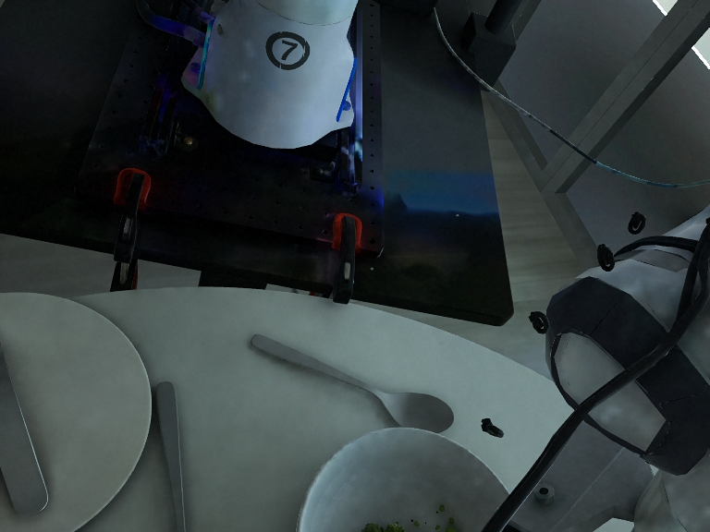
[request] Where along the depth axis is the spot at pixel x=116, y=286, counting from the camera?
[reply] The spot at pixel x=116, y=286 has a depth from the camera of 60.8 cm.
[request] From the camera's point of view, which is nearer: the spot at pixel x=3, y=319 or the spot at pixel x=246, y=187?
[reply] In this photo, of the spot at pixel x=3, y=319 and the spot at pixel x=246, y=187, the one closer to the camera is the spot at pixel x=3, y=319.
[request] I want to know how far the silver spoon at x=410, y=411 is from the camera.
[reply] Seen from the camera, the silver spoon at x=410, y=411 lies at a depth of 56.9 cm.
[request] Please compare the spot at pixel x=294, y=62 and the spot at pixel x=258, y=444 and say which is nearer to the camera.
[reply] The spot at pixel x=294, y=62 and the spot at pixel x=258, y=444 differ in depth, and the closer of them is the spot at pixel x=258, y=444.
[request] what's the real distance the silver spoon at x=410, y=411 to the spot at pixel x=294, y=62
[reply] The distance separating the silver spoon at x=410, y=411 and the spot at pixel x=294, y=62 is roughly 33.4 cm.
[request] Calculate the distance from the spot at pixel x=246, y=187 to the spot at pixel x=189, y=246.
[reply] Going straight from the spot at pixel x=246, y=187 to the spot at pixel x=189, y=246 covers 8.9 cm.
